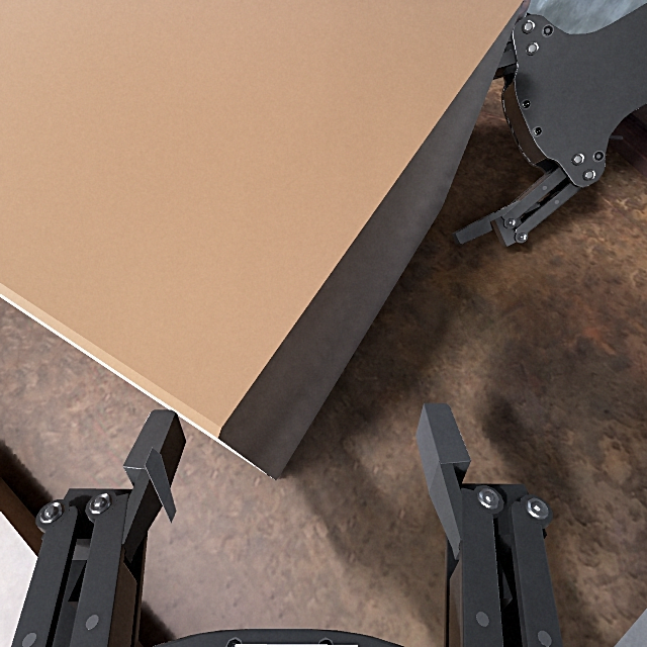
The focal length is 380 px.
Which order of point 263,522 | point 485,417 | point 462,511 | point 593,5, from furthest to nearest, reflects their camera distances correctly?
point 593,5 > point 485,417 > point 263,522 > point 462,511

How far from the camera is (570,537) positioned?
170 millimetres

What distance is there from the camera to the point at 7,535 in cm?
15.3

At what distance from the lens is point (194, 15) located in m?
0.142

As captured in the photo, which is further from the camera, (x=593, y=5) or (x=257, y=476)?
(x=593, y=5)

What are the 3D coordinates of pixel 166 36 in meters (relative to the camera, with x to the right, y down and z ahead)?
(-0.056, -0.102, 0.136)

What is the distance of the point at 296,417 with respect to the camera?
0.145 meters

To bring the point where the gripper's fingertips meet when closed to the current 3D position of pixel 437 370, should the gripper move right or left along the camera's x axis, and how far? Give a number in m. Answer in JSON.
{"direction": "right", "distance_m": 0.068}

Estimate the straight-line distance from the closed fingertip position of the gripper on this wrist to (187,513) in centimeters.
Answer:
9.7

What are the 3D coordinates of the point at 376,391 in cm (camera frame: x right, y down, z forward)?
(2.7, 3.5, 19.8)

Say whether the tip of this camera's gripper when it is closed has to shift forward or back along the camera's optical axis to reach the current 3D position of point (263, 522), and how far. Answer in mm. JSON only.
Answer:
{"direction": "forward", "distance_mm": 57}

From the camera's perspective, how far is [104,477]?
7.05 inches

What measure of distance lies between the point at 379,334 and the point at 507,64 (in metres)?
0.157

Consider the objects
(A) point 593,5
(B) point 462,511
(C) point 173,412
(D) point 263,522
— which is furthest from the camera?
(A) point 593,5

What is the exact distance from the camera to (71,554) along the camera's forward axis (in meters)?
0.082

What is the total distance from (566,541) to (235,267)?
0.185 meters

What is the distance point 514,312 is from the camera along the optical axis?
0.219 metres

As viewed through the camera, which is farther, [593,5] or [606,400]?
[593,5]

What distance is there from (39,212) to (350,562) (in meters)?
0.170

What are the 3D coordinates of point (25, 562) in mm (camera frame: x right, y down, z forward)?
(-115, 93, 148)

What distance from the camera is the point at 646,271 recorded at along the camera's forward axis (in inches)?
9.15

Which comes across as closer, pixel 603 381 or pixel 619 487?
pixel 619 487

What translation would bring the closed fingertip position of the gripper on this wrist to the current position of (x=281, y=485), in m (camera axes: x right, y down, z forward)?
(-0.012, 0.045, 0.063)

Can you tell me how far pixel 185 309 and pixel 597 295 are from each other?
237 mm

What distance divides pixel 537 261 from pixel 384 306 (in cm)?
10.1

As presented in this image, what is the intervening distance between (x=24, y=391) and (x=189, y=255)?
167mm

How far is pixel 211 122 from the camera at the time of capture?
0.380ft
